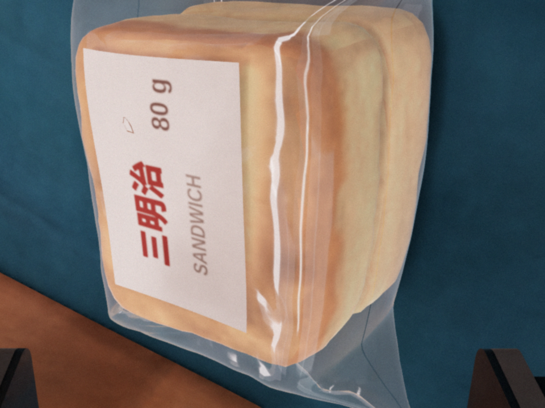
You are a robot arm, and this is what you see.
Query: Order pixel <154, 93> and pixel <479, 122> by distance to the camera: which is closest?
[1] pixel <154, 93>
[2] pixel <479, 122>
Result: 1
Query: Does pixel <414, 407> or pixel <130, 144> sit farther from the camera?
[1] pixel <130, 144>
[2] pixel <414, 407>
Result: 2
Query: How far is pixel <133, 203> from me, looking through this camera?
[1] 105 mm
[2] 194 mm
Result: 2
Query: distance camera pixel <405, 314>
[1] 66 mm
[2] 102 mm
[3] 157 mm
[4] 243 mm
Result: 4
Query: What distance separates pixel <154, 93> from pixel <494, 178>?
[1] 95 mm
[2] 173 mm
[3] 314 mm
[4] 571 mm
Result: 1
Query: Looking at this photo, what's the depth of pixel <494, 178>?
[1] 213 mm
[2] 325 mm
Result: 1
